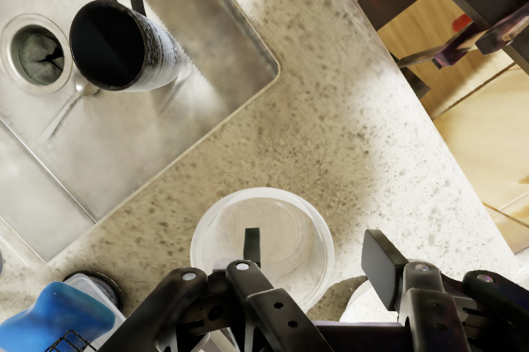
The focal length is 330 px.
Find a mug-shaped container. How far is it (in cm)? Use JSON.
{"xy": [137, 49], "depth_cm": 46.7}
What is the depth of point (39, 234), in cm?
46.6
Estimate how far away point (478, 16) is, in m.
0.325
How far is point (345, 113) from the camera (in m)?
0.346
